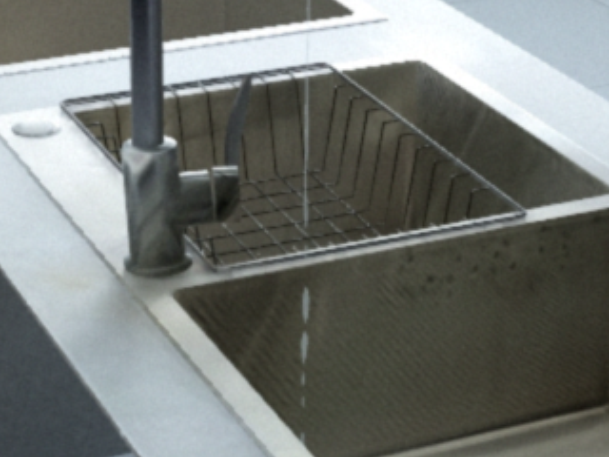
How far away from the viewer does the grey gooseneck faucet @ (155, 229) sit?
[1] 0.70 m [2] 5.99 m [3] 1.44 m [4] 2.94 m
3
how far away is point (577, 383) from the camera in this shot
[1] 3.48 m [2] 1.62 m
2
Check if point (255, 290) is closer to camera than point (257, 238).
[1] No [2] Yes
2
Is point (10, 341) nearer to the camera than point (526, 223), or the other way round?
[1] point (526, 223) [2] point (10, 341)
1
